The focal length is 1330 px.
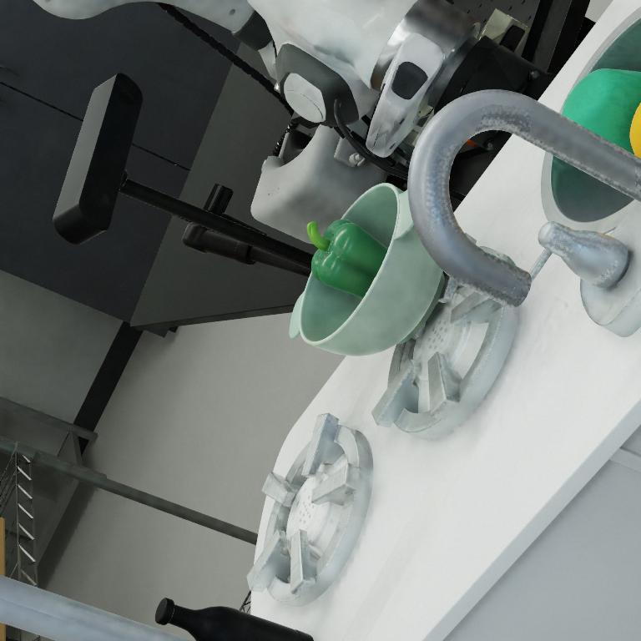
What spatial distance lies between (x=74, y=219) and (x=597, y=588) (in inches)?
18.61

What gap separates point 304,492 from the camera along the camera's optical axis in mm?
961

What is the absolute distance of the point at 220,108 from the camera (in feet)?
7.785

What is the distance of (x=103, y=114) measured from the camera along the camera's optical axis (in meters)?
1.063

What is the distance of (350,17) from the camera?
3.332 feet

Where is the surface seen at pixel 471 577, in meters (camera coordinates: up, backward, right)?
(-0.145, -0.748, 0.085)

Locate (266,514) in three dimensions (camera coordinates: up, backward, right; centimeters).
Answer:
(-15.1, -103.5, -4.2)

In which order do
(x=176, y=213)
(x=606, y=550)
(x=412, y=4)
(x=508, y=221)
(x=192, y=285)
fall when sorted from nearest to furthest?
(x=606, y=550) → (x=508, y=221) → (x=412, y=4) → (x=176, y=213) → (x=192, y=285)

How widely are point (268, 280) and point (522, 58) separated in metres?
0.763

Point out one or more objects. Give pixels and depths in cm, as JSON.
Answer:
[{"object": "tap spout", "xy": [480, 264], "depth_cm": 62.9}, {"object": "tap knob", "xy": [580, 248], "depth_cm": 69.6}, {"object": "green pepper", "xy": [345, 268], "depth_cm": 88.6}]

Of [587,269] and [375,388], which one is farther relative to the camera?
[375,388]

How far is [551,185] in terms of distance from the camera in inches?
33.28

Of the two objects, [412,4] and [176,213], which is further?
[176,213]

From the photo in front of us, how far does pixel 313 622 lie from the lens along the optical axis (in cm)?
89.4

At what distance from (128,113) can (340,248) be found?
0.953ft

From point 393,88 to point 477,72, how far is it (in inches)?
2.79

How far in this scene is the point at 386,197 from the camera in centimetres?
90.1

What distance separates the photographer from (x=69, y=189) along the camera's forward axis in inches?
40.07
